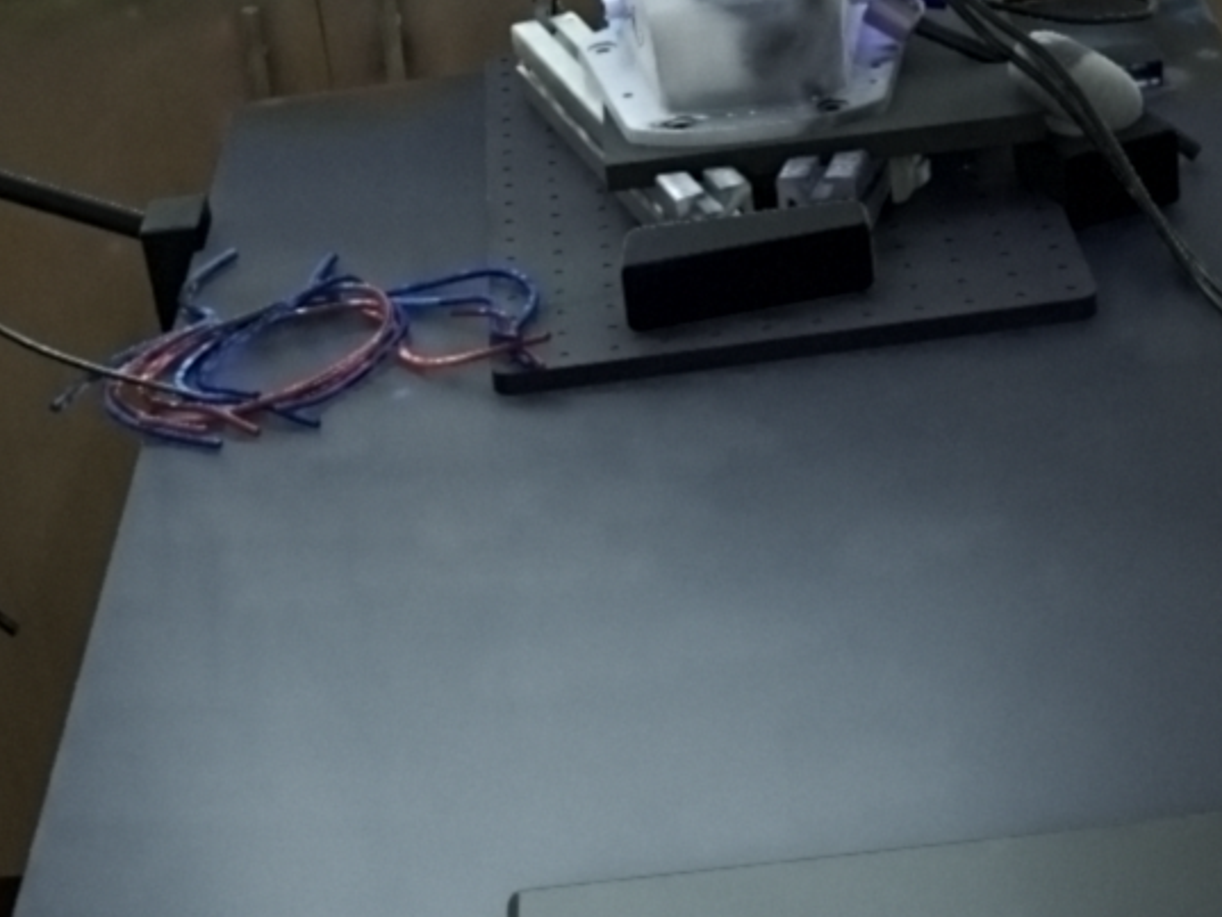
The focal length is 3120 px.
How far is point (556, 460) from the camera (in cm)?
148.3
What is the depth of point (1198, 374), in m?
1.483
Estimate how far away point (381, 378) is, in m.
1.584
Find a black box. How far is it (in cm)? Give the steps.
Position in the image: (799, 265)
Endpoints: (621, 283), (873, 241)
Apparent size = √((873 − 621)² + (283 − 241)²) = 255 px
True size ≈ 12.8 cm
Depth = focal length × true size / apparent size = 3120 × 12.8 / 255 = 156.6 cm
